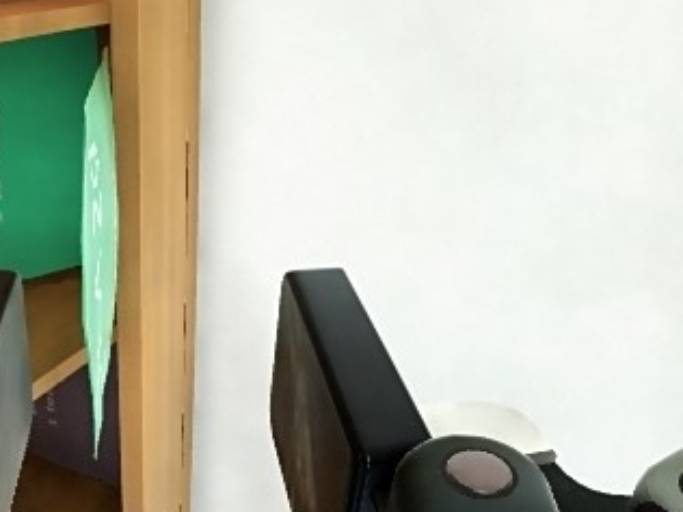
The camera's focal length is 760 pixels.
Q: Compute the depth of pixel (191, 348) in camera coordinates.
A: 184 millimeters from the camera.
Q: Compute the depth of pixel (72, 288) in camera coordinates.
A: 174 millimeters from the camera.
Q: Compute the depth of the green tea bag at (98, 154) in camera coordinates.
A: 112 millimeters from the camera.
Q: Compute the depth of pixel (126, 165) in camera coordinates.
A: 146 millimeters from the camera.
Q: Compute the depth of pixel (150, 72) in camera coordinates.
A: 141 millimeters from the camera.
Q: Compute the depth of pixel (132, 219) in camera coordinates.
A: 150 millimeters from the camera.
